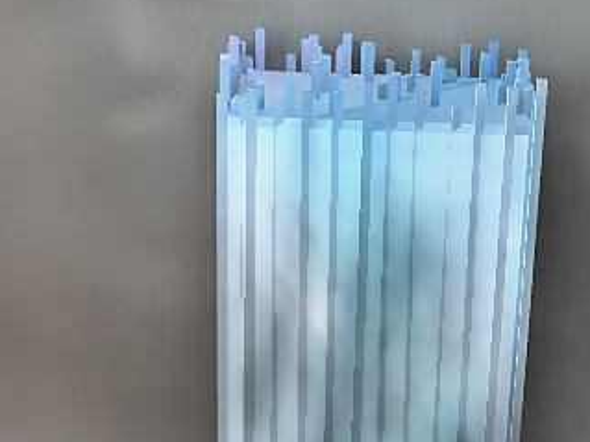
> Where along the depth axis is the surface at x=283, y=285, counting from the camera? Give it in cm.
roughly 9.9 cm
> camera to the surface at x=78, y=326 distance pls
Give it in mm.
roughly 120 mm
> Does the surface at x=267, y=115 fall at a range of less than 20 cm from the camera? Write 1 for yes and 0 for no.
1
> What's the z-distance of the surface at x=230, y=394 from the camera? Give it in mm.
roughly 102 mm
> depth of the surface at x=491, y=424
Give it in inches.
roughly 4.0 in
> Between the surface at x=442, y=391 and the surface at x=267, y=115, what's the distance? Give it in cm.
roughly 2.7 cm
